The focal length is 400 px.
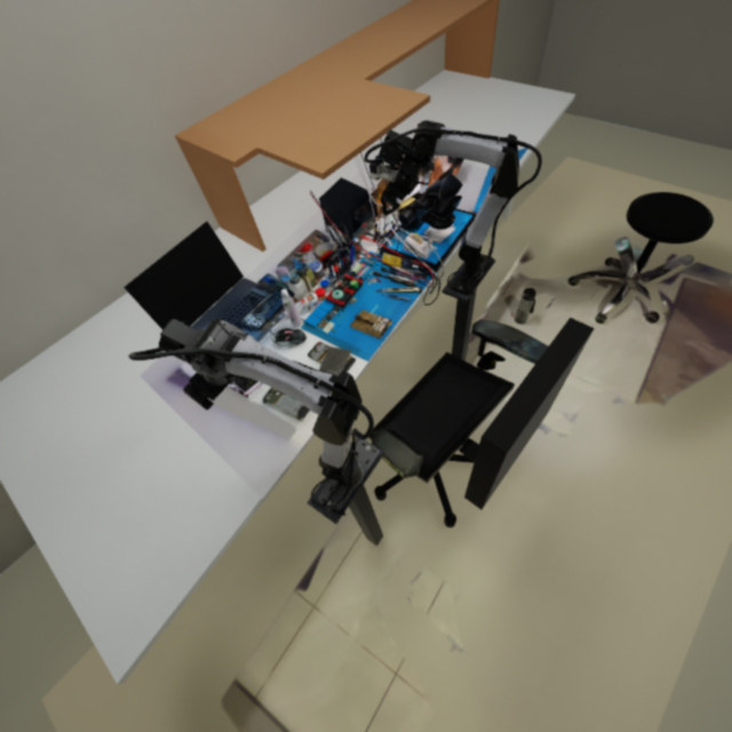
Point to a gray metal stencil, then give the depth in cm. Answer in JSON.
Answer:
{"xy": [340, 359], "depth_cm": 130.5}

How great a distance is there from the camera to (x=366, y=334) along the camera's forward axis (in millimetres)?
1358

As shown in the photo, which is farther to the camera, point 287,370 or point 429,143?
point 429,143

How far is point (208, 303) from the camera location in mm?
1503

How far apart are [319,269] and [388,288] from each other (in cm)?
26.9

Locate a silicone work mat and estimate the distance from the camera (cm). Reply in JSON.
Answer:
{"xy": [334, 327], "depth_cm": 139.2}

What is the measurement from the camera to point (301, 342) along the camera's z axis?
136.3 centimetres

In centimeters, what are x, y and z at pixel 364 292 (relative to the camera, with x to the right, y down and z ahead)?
(-0.6, -26.9, 146.9)

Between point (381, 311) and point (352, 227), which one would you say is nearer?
point (381, 311)

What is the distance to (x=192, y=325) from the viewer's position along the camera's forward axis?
4.823 ft

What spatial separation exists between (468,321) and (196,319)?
1040 mm

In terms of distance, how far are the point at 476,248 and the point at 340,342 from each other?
53.7cm

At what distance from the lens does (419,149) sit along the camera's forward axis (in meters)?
1.063

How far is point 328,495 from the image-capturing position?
1.042 m

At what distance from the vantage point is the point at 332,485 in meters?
1.057

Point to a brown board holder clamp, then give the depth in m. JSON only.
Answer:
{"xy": [365, 321], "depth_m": 1.384}

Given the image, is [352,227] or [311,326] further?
[352,227]

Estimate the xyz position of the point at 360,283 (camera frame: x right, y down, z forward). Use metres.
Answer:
(-0.019, -0.301, 1.465)

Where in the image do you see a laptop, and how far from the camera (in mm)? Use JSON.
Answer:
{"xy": [165, 293], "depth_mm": 1380}

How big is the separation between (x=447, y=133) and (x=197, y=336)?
81.8 centimetres

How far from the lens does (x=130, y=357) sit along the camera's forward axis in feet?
2.205
